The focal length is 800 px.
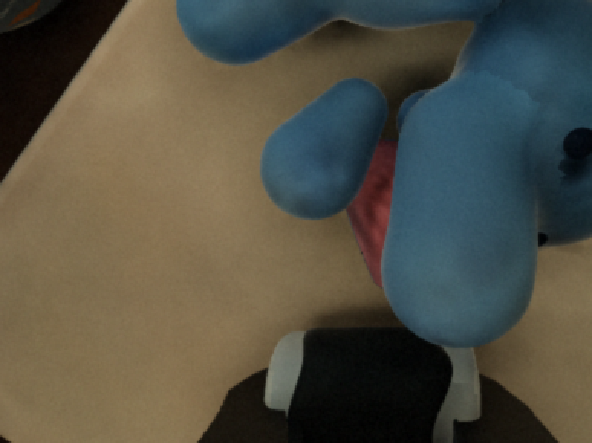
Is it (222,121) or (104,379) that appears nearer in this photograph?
(222,121)

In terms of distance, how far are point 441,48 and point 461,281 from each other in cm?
5.4

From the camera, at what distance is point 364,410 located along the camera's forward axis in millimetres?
122

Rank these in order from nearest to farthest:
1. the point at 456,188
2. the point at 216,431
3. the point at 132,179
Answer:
1. the point at 456,188
2. the point at 216,431
3. the point at 132,179

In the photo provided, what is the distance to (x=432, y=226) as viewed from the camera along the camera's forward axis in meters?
0.087

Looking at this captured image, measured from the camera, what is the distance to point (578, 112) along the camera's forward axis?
3.85 inches

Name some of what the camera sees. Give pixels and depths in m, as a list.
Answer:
- blue plush elephant toy [528, 136]: 0.096 m

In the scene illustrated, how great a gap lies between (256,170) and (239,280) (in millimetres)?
21

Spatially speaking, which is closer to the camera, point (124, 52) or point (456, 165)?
point (456, 165)

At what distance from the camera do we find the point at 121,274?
0.146 metres

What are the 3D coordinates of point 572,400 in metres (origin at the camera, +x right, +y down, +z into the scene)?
(0.051, 0.033, 0.147)

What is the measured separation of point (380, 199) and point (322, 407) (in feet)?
0.116

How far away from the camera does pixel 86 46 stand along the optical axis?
234 mm

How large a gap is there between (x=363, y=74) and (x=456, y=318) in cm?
5.6

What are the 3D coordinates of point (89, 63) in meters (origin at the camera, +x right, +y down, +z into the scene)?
(-0.034, -0.026, 0.134)

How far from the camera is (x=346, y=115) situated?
0.351ft

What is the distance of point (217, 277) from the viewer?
0.145 m

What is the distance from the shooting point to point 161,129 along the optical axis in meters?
0.136
